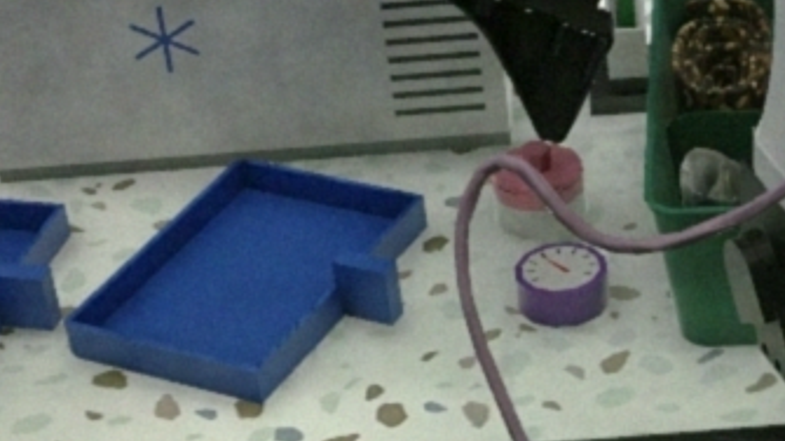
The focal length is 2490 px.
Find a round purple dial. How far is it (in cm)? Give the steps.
Pixel: (577, 277)
Endpoints: (515, 290), (608, 279)
Size in the image = sqrt((608 - 515)^2 + (290 - 279)^2) = 94 px
Real size ≈ 4.6 cm
Distance = focal length * real size / size in the image = 2490 * 4.6 / 94 = 121.9 cm
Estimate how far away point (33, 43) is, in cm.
134.2
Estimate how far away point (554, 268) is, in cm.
124.1
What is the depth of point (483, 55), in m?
1.347
